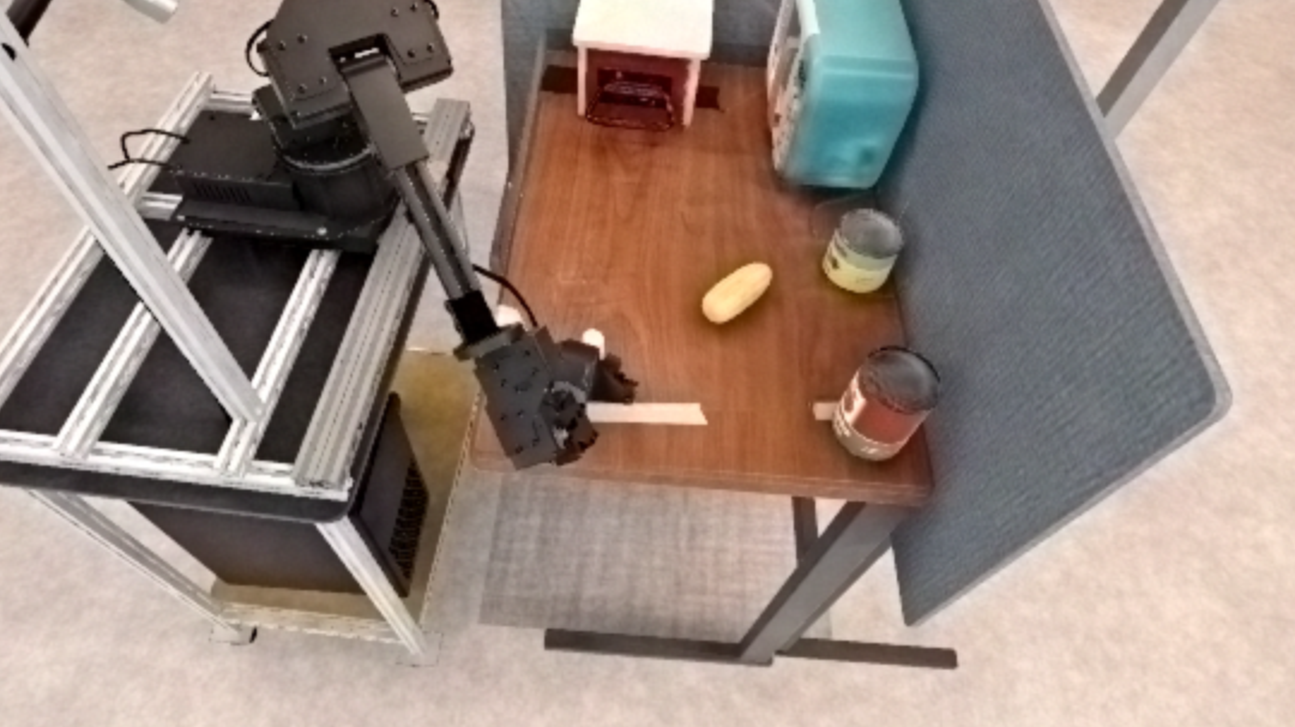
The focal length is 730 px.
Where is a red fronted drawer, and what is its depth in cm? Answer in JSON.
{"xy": [655, 99], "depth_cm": 83.5}
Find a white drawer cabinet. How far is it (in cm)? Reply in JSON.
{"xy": [607, 20], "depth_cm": 81.1}
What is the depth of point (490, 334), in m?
0.47
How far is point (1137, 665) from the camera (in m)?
1.21
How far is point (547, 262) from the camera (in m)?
0.74
